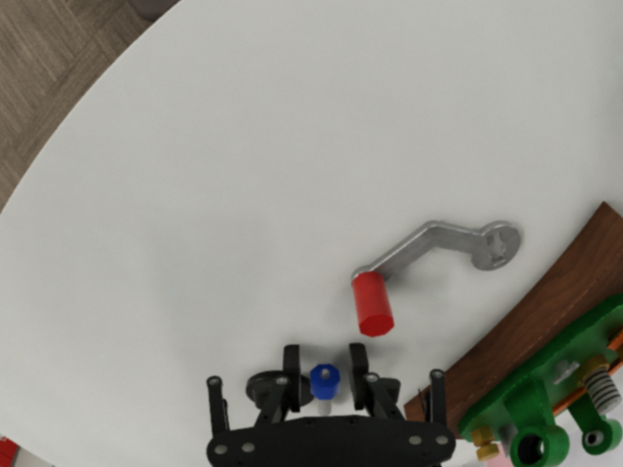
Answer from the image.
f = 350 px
Prompt: Where's pixel 189,401 relative to you, gripper frame, all three ways? A rough figure will do. Answer in a sentence.
Response: I'd say 9 cm to the left, 6 cm down and 2 cm forward.

Prompt: Where's pixel 98,382 relative to you, gripper frame, all three ways? A rough figure will do. Answer in a sentence.
Response: I'd say 16 cm to the left, 5 cm down and 2 cm forward.

Prompt: Where's pixel 110,419 relative to you, gripper frame, all three ways? A rough figure will do. Answer in a sentence.
Response: I'd say 19 cm to the left, 12 cm down and 4 cm forward.

